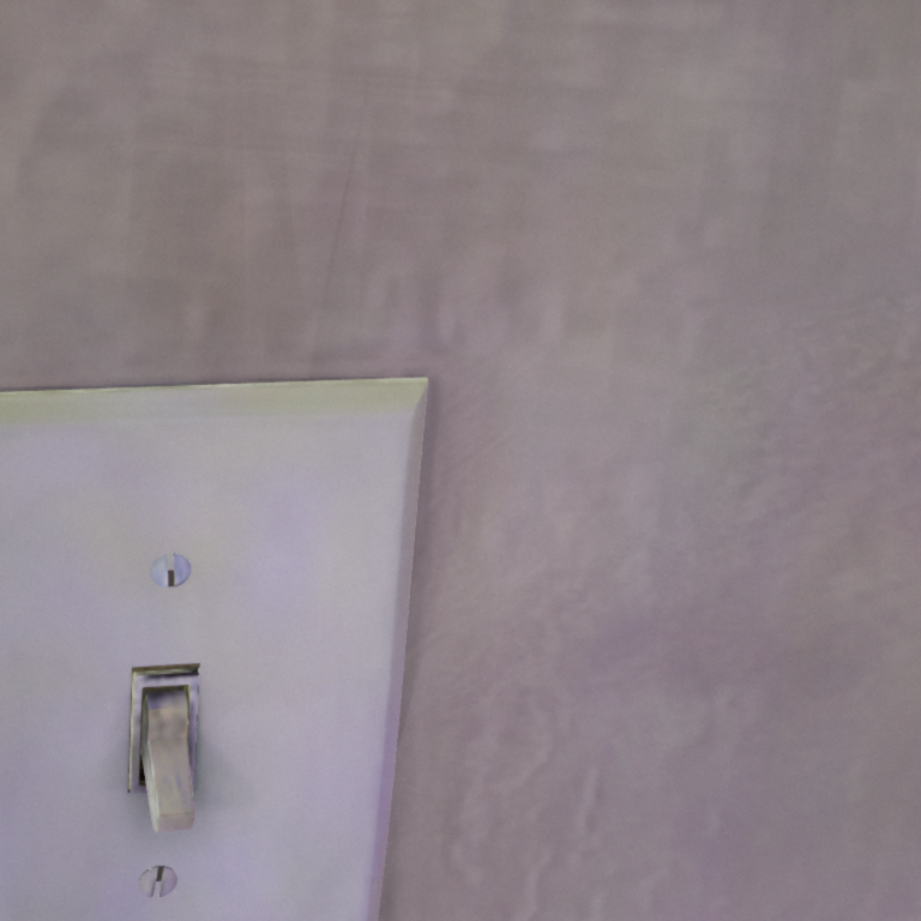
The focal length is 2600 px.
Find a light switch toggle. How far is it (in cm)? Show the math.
Location: (168, 728)
Endpoints: (161, 692), (170, 830)
Apparent size = √((170 − 161)² + (830 − 692)²) = 138 px
Real size ≈ 2.3 cm
Depth = focal length × real size / apparent size = 2600 × 2.3 / 138 = 43.3 cm
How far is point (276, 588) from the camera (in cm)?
41.9
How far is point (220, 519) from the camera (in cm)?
41.0
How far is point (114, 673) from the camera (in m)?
0.419
